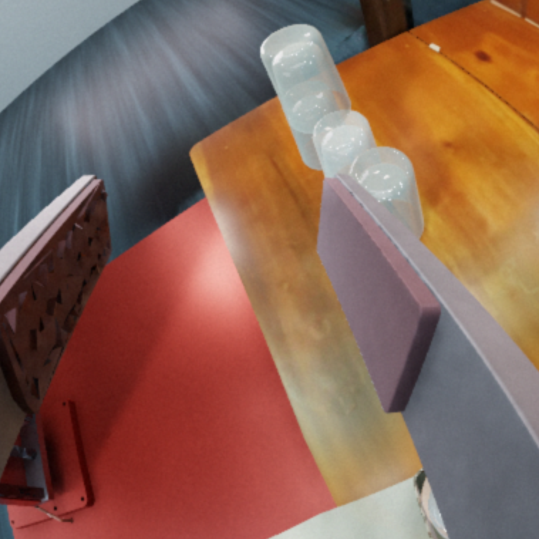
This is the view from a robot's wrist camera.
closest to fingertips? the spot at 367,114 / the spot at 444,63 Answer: The spot at 367,114.
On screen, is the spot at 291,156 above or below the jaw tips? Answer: Above.
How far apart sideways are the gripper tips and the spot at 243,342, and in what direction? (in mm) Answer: 27 millimetres right.
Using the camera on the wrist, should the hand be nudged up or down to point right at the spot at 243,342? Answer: Down.
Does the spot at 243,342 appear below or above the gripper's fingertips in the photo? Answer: Below.
